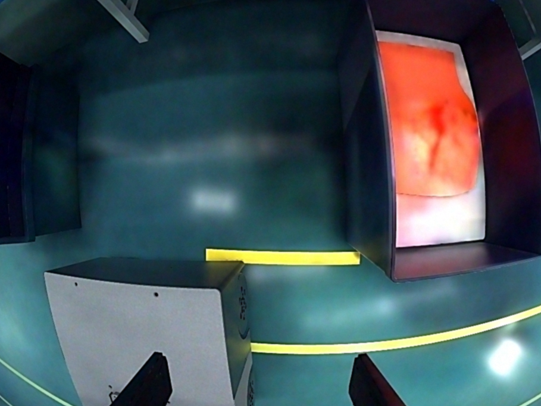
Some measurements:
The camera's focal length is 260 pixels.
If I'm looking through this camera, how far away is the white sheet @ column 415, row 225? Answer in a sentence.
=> Seen from the camera, the white sheet @ column 415, row 225 lies at a depth of 58.5cm.
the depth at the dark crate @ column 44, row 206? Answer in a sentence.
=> The distance between the lens and the dark crate @ column 44, row 206 is 66.4cm.
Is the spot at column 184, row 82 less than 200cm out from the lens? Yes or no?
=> yes
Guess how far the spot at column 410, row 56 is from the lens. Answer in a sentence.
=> From the lens, the spot at column 410, row 56 is about 57.5cm away.
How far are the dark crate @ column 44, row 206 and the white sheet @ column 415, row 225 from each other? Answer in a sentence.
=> Taking depth into account, the dark crate @ column 44, row 206 and the white sheet @ column 415, row 225 are 112.4cm apart.
